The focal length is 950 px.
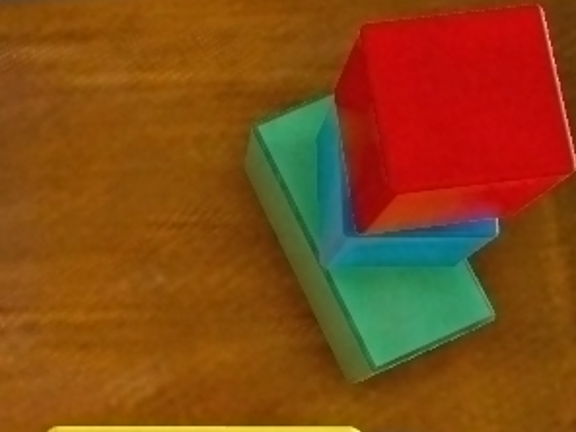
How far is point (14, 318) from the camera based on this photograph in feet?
0.741

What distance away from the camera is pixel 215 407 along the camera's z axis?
0.742 ft

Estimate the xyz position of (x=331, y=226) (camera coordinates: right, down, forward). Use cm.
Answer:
(0.8, 0.2, 19.2)

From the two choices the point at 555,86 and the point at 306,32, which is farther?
the point at 306,32

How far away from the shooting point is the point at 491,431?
233 millimetres

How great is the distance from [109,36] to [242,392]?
9.8cm

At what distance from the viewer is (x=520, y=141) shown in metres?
0.156

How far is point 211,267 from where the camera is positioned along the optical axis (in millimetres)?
235

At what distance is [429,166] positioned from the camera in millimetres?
153

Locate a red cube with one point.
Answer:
[431,162]

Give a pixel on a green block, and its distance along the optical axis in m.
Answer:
(397,306), 0.207 m

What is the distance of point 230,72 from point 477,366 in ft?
0.315

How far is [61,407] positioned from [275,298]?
0.191 ft

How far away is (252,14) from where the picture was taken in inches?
9.98

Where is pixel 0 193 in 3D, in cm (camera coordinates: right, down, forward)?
(-7.2, -0.6, 23.3)

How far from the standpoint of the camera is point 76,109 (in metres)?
0.241

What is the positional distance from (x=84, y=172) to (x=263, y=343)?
6.2 cm

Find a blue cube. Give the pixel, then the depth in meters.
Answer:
[384,253], 0.194 meters

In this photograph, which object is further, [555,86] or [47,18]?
[47,18]
